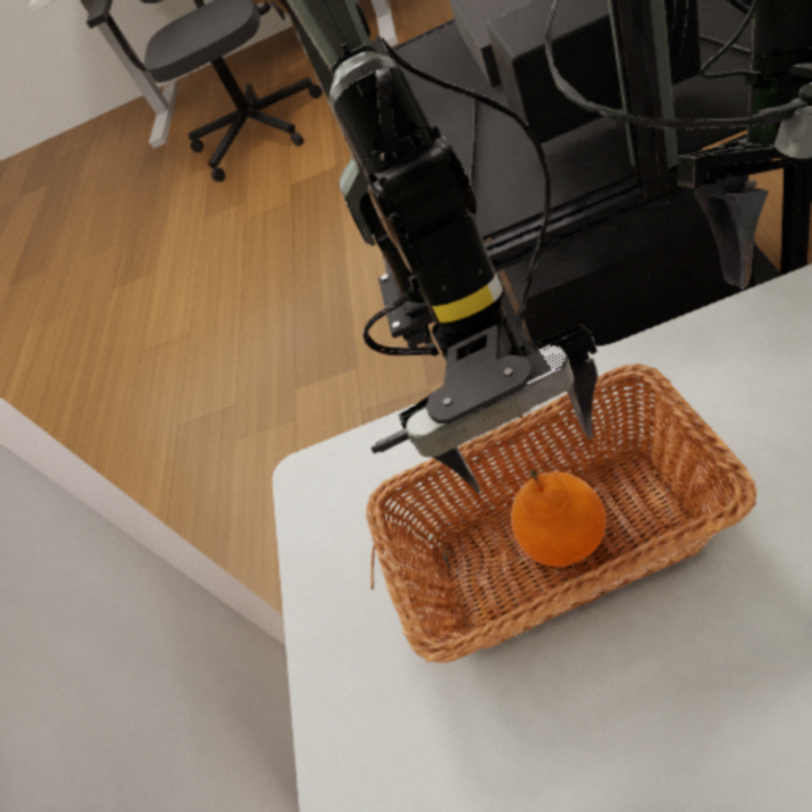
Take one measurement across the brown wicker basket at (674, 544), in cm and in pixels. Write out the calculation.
Physical size ≈ 30.2 cm
Edges: (388, 590), (714, 432)
Apparent size = √((714 - 388)² + (590 - 432)²) = 362 px
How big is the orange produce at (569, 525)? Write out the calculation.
Physical size ≈ 8.2 cm
Edges: (515, 498), (600, 541)
Apparent size = √((600 - 515)² + (541 - 498)²) = 95 px
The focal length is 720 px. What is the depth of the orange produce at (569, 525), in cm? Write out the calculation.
Depth = focal length × physical size / apparent size = 720 × 8.2 / 95 = 62.1 cm
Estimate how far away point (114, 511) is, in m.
0.981
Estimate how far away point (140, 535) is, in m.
1.010
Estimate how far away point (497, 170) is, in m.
1.040
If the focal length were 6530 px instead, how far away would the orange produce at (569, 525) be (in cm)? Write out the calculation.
Depth = focal length × physical size / apparent size = 6530 × 8.2 / 95 = 563.6 cm
